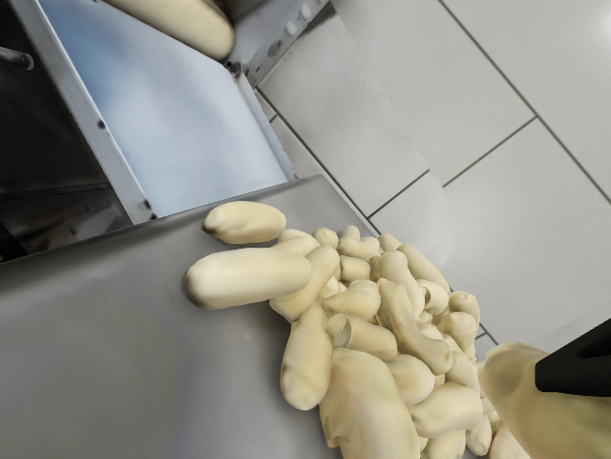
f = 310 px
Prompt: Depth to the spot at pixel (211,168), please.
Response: Roughly 0.348 metres.

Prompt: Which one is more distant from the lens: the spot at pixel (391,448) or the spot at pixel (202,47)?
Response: The more distant is the spot at pixel (202,47).

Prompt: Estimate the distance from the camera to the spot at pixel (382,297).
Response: Somewhere near 0.269 metres.

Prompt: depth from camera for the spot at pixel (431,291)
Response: It's roughly 0.308 metres from the lens.

